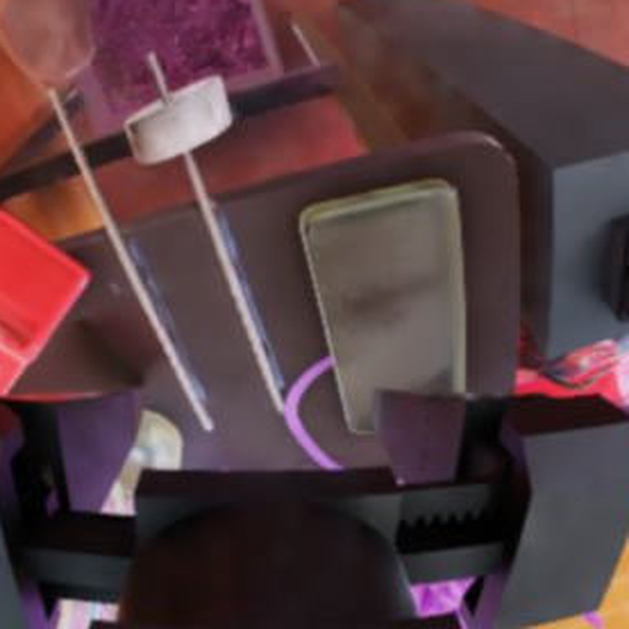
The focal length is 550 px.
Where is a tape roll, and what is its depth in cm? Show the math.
Position in the image: (162, 130)
Edge pixels: (131, 142), (226, 100)
Span in the image = √((226 − 131)² + (142 − 100)²) = 104 px
Real span ≈ 4.5 cm
Distance from the camera = focal length × real span ÷ span in the image = 550 × 4.5 ÷ 104 = 23.8 cm
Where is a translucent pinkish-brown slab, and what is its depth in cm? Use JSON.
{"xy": [28, 10], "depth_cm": 68.9}
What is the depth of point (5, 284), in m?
0.228
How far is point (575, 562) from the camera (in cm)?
9.9
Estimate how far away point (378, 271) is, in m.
0.263
